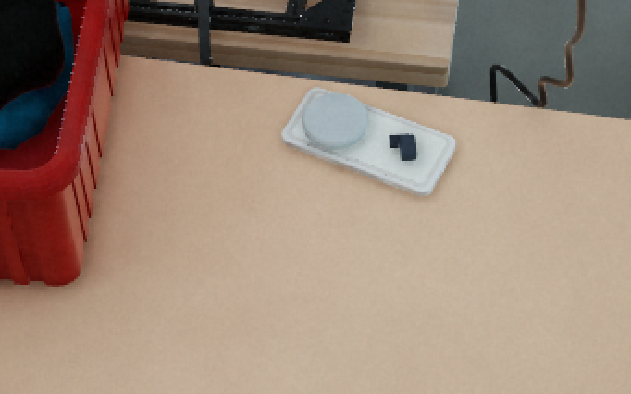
How far is the point at (141, 298) from me, looking through this camera? In m, please. No need to be exact. 1.8
How far away does the white rectangular tray at (411, 174) sit from the point where this was shot? In m, please. No need to be exact. 1.8
Report the depth value at the point at (132, 228). In m, please. No need to be exact. 1.8
Estimate depth: the point at (350, 381). In m, please. No need to be exact. 1.7
Next, the distance between the point at (132, 228) and the white rectangular tray at (411, 174). In m, please. No need to be exact. 0.3
Estimate, in the real 3D scene, the distance from the point at (115, 160) to the point at (322, 98). In m, please. No need to be exact. 0.2
What's the range from the camera to the point at (496, 261)? In m, please. No need to be exact. 1.8
Judging from the image, how far is the point at (496, 261) from the point at (141, 298)? In m, please. No need to be exact. 0.4
